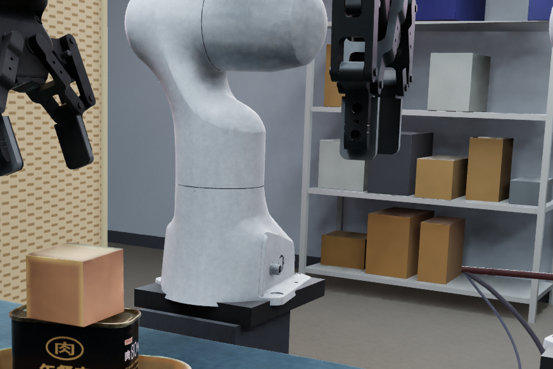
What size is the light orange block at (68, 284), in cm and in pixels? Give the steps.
Actual span ≈ 7.1 cm
Edge pixels: (26, 285), (123, 284)
Apparent span = √((123 − 26)² + (285 − 284)²) = 97 px
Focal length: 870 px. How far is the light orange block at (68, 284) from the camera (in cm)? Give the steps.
Depth = focal length × actual span / apparent span = 870 × 7.1 / 97 = 63.7 cm
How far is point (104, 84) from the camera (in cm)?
191.9
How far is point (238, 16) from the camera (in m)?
0.981
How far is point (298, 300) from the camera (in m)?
1.124
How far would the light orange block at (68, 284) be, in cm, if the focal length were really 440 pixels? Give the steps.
Depth = focal length × actual span / apparent span = 440 × 7.1 / 97 = 32.2 cm
